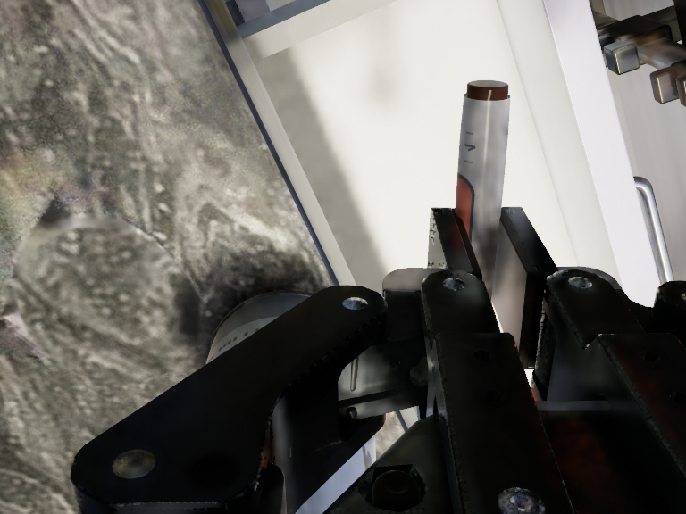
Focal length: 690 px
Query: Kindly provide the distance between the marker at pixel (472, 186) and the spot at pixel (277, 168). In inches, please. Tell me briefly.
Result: Close to 5.9 in.
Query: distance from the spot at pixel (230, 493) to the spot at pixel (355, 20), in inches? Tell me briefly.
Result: Best guess: 15.8 in.
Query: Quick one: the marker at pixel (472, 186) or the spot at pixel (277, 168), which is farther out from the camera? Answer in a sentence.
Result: That's the spot at pixel (277, 168).
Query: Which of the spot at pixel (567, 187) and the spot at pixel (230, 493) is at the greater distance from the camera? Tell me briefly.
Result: the spot at pixel (567, 187)
